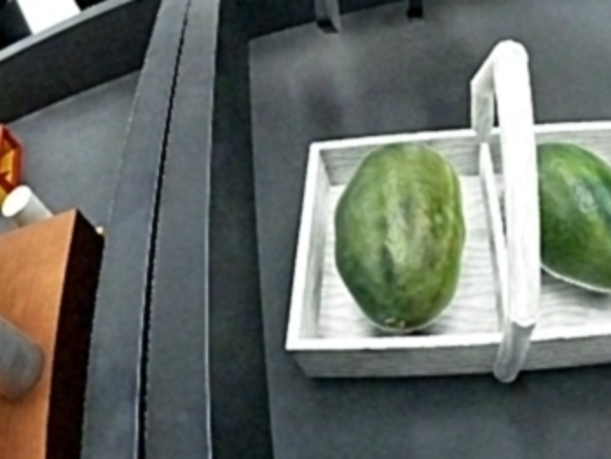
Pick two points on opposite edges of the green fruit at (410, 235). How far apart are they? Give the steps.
Actual size ~ 5.6 cm
Opposite edges: (333, 235), (466, 235)
Apparent size = 466 - 333 = 133 px
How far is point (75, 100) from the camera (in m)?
0.441
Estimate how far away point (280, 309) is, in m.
0.256
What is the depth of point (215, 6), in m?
0.325
